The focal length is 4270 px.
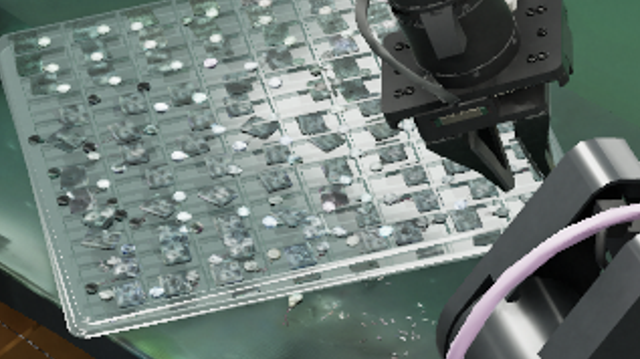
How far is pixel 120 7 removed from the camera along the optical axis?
2.650 metres

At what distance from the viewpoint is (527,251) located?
5.650 ft

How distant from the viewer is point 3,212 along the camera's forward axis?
2.501 meters

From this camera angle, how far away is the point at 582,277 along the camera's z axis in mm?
1754

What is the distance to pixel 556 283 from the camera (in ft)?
5.723

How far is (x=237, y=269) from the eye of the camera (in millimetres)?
2424

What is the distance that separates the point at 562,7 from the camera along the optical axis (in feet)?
7.497

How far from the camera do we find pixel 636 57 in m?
2.559
